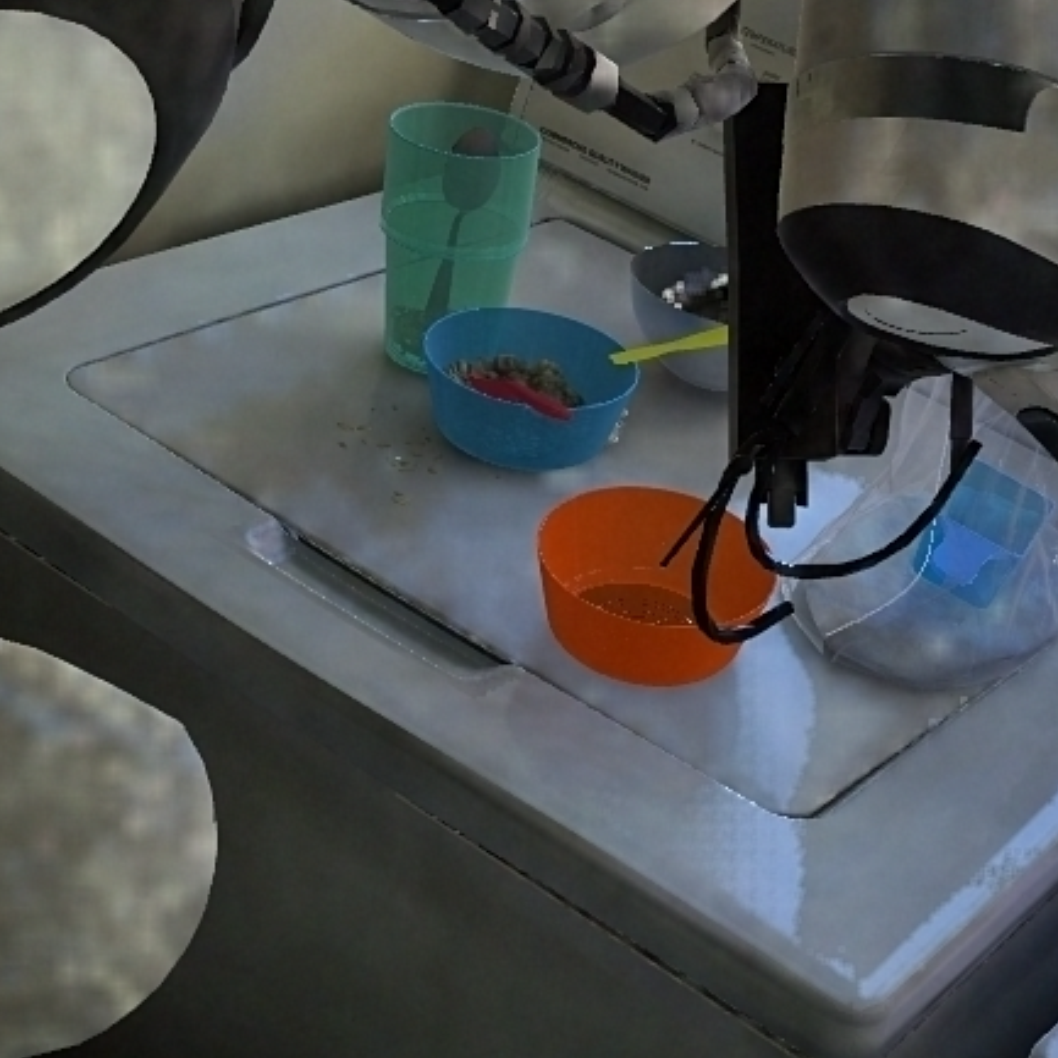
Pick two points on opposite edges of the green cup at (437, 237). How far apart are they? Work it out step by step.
Physical size ≈ 7.9 cm
Edge pixels: (384, 233), (525, 246)
Apparent size = √((525 − 384)² + (246 − 233)²) = 142 px
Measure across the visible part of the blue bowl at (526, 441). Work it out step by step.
Physical size ≈ 11.5 cm
Edge pixels: (430, 389), (632, 389)
Apparent size = 632 − 430 = 202 px
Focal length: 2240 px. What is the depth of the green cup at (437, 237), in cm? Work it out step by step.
Distance from the camera = focal length × physical size / apparent size = 2240 × 7.9 / 142 = 124.6 cm
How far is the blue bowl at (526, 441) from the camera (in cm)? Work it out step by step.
Distance from the camera = focal length × physical size / apparent size = 2240 × 11.5 / 202 = 127.5 cm
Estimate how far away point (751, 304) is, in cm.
78.2
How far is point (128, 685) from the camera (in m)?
1.137
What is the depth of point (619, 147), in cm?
155.7
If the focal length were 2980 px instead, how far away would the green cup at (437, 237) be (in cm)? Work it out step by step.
Distance from the camera = focal length × physical size / apparent size = 2980 × 7.9 / 142 = 165.8 cm
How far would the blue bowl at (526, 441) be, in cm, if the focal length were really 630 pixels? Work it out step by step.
Distance from the camera = focal length × physical size / apparent size = 630 × 11.5 / 202 = 35.9 cm
